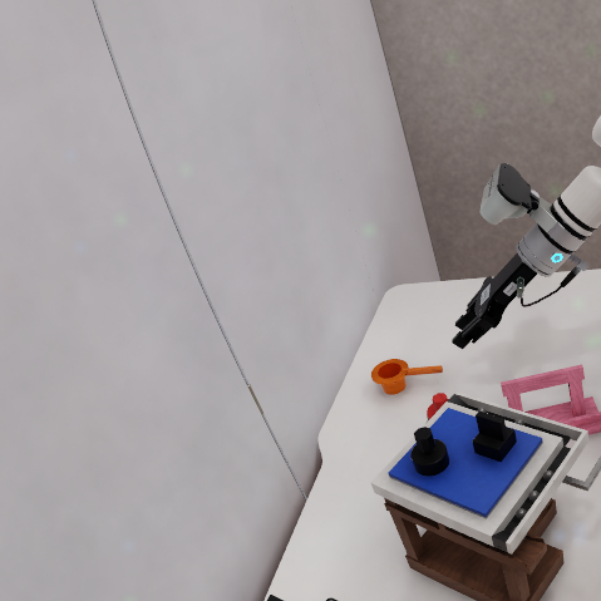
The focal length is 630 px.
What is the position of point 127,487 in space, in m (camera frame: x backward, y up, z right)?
(-0.526, -0.161, -0.157)

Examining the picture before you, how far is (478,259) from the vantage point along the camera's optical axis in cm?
143.7

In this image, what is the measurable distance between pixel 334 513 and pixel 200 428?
0.203 m

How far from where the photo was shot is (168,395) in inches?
23.24

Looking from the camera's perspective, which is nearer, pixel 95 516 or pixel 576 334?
pixel 95 516

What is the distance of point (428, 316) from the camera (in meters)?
1.003

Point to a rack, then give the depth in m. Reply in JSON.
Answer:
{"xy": [571, 412], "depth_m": 0.700}

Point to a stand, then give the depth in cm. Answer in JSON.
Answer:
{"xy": [501, 547], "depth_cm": 44.7}

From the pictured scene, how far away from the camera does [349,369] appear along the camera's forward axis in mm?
951

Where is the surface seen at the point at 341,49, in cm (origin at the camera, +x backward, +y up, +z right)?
(-102.1, 43.0, 5.9)

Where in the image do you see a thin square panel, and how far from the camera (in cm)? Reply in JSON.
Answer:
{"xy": [486, 488], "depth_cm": 48.2}

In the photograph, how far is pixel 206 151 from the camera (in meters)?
0.668

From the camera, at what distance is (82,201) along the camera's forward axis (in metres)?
0.509

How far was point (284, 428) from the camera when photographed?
2.530 feet

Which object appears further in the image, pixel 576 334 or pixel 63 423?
pixel 576 334

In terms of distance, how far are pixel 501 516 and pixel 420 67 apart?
3.371ft

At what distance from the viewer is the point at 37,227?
46.5 centimetres

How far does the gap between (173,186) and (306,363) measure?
0.324 meters

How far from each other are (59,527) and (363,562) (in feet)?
1.091
